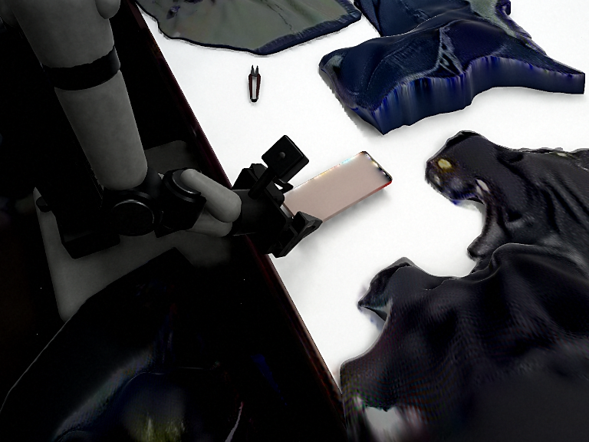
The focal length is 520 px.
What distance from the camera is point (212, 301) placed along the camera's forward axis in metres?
1.199

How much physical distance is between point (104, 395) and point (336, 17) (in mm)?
889

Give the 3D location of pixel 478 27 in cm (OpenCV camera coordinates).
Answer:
(32.7, -34.3, 92.6)

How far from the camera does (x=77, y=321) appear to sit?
1231 millimetres

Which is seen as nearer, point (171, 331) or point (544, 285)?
point (544, 285)

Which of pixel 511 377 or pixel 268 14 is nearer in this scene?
pixel 511 377

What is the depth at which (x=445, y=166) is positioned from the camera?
2.651 ft

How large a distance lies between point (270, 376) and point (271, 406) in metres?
0.148

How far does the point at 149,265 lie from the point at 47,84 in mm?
502

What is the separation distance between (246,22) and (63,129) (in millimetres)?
434

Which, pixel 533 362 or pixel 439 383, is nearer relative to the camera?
pixel 533 362

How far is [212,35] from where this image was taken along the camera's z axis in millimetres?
983

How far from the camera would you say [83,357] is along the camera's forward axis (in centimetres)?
113.5

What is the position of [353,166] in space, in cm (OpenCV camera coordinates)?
(9.0, -8.2, 79.0)

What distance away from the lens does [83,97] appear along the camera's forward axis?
1.505 ft

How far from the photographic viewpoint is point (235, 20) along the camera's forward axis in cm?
99.7

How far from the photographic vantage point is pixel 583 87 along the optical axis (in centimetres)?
91.2
